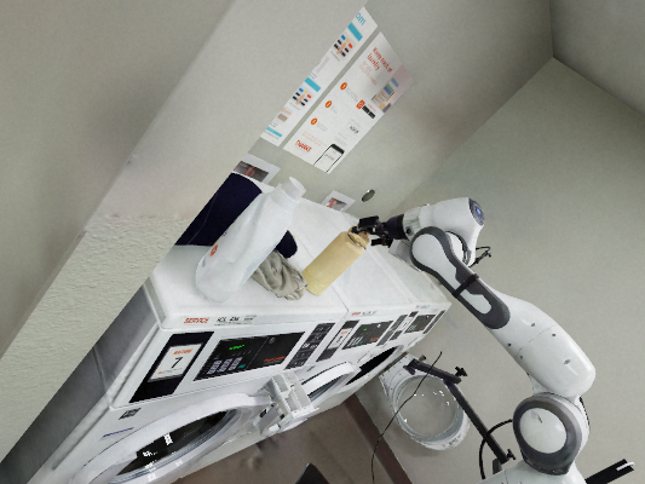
Q: Find the distance between the washer detergent drawer at <297, 399> and the camera.
(A) 57cm
(B) 26cm
(C) 12cm
(D) 124cm
A: (D) 124cm
Q: The yellow water bottle at <334, 251> or the translucent white detergent jug at <272, 220>, which one's closer?
(A) the yellow water bottle
(B) the translucent white detergent jug
A: (B) the translucent white detergent jug
Q: Which is nearer to us in this shot, the surface at <560, 176> or the washing machine door at <174, 437>?
(A) the surface at <560, 176>
(B) the washing machine door at <174, 437>
A: (B) the washing machine door at <174, 437>
Q: What's the camera depth reading for the surface at <272, 214>?
(A) 46cm
(B) 78cm
A: (B) 78cm
